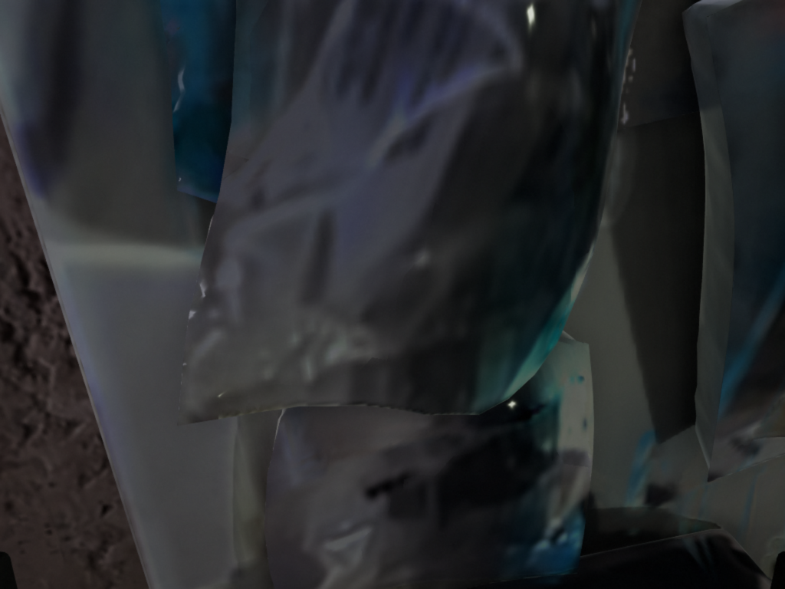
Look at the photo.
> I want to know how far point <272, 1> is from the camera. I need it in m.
approximately 0.172 m
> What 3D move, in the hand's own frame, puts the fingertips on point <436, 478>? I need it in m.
right: 0.011 m / down: 0.077 m / forward: 0.125 m
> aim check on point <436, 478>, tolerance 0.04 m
no
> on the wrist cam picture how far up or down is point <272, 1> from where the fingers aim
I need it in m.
up: 0.054 m
